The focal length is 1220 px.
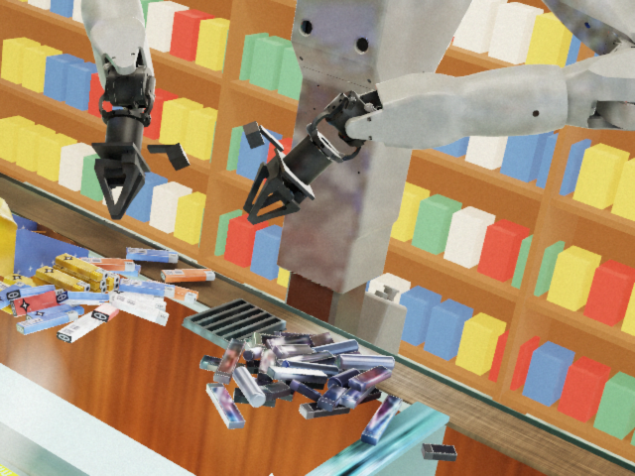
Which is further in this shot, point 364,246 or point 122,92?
point 364,246

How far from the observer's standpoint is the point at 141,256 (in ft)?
6.37

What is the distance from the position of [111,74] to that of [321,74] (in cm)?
46.7

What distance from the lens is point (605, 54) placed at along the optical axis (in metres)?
1.92

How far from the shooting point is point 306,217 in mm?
2355

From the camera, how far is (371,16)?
6.887 feet

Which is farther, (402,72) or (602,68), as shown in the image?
(402,72)

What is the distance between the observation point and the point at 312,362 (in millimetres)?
1678

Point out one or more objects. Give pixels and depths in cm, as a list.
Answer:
- flat lighter (377, 371): 165.9 cm
- round silver lighter (249, 393): 156.1 cm

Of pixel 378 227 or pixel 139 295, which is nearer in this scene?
pixel 139 295

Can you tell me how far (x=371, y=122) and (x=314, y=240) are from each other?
604 millimetres

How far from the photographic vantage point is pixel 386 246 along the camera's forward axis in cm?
243.7

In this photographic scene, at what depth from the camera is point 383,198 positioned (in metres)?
2.33

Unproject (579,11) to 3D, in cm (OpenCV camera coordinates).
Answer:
(40.9, -35.4, 189.7)

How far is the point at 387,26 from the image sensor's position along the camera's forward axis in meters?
2.11

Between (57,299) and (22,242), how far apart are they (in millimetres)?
133

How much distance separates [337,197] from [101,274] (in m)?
0.65

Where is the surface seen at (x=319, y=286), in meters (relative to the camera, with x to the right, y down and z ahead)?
(0.005, 0.095, 2.396)
